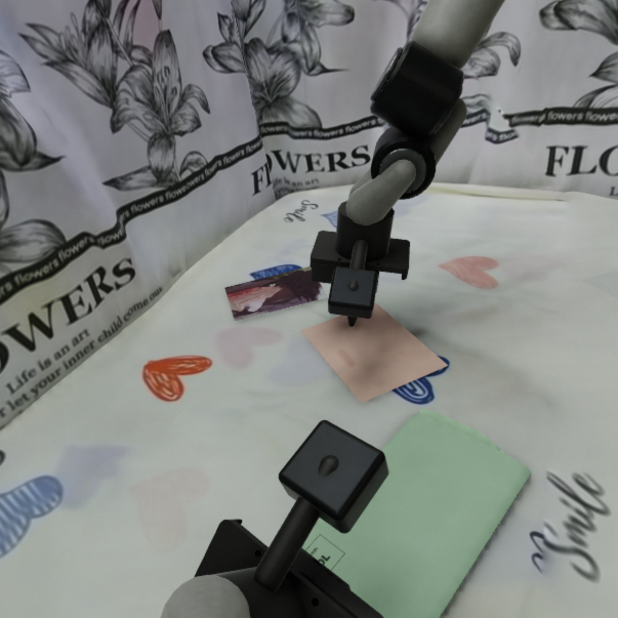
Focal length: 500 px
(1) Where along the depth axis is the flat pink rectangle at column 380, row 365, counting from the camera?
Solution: 0.536 metres
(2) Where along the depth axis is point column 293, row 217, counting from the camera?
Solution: 0.879 metres
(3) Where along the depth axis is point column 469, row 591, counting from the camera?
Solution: 0.341 metres
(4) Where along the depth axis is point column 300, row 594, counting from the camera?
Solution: 0.245 metres
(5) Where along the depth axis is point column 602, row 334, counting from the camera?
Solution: 0.543 metres
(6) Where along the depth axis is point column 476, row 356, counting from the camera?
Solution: 0.536 metres
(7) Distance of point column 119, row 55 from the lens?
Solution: 0.553 metres
